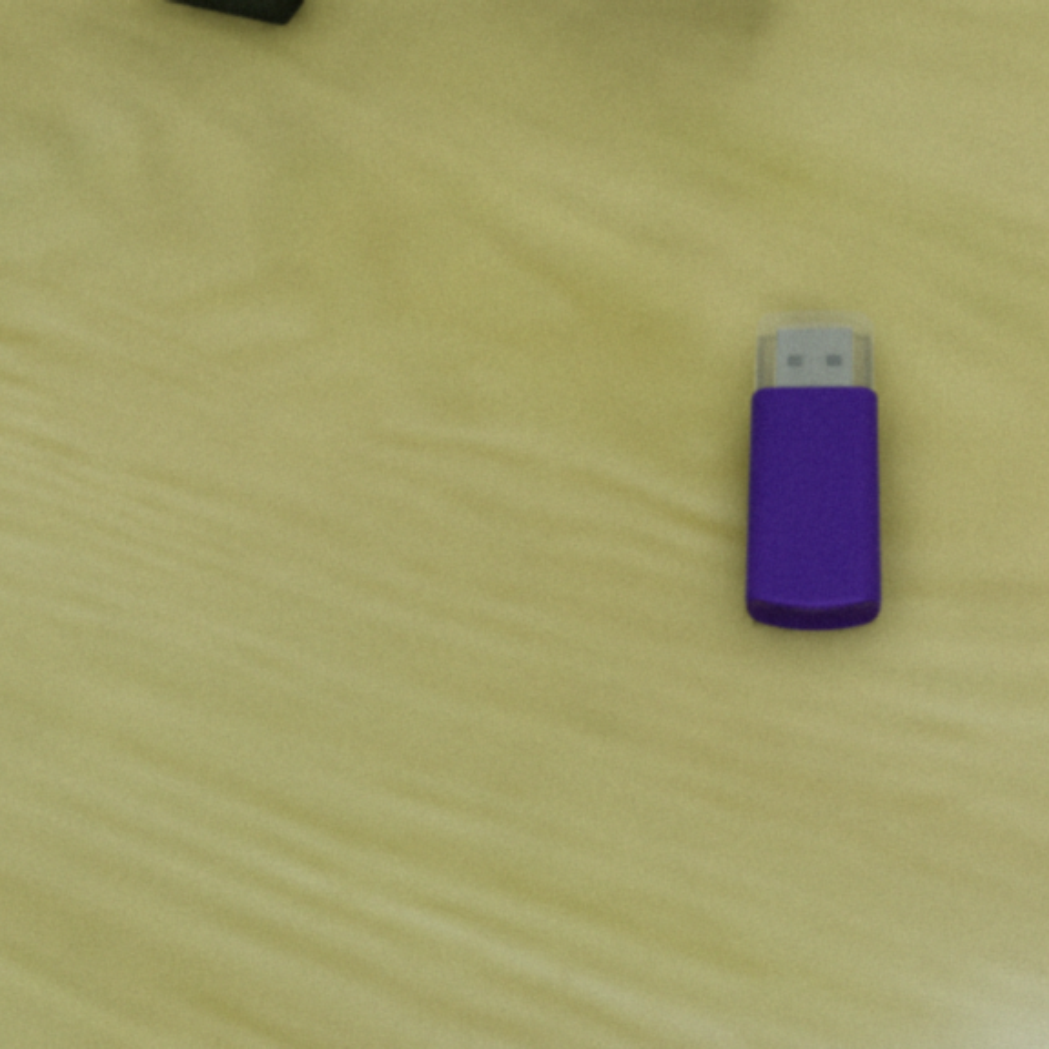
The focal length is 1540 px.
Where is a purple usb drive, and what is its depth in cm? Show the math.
Position in the image: (835, 432)
Edges: (748, 508), (879, 508)
Size in the image = 879 - 748 = 131 px
Physical size ≈ 1.9 cm
Distance = focal length × physical size / size in the image = 1540 × 1.9 / 131 = 22.3 cm
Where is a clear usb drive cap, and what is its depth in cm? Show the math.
Position in the image: (838, 334)
Edges: (755, 350), (874, 350)
Size in the image = 874 - 755 = 119 px
Physical size ≈ 1.8 cm
Distance = focal length × physical size / size in the image = 1540 × 1.8 / 119 = 23.3 cm
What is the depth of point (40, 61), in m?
0.305
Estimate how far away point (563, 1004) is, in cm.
20.1
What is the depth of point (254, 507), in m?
0.246
